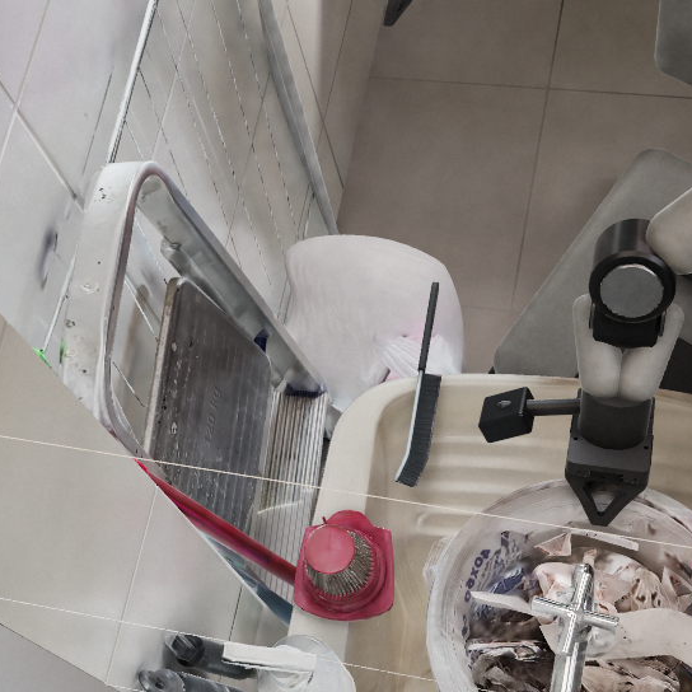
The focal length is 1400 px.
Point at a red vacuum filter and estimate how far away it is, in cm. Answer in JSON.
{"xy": [344, 545], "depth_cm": 132.3}
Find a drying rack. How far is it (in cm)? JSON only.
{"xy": [272, 48], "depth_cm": 199.5}
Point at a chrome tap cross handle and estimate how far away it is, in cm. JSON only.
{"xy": [576, 618], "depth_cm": 99.7}
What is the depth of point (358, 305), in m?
2.07
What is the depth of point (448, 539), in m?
1.24
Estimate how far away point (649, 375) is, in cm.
112.0
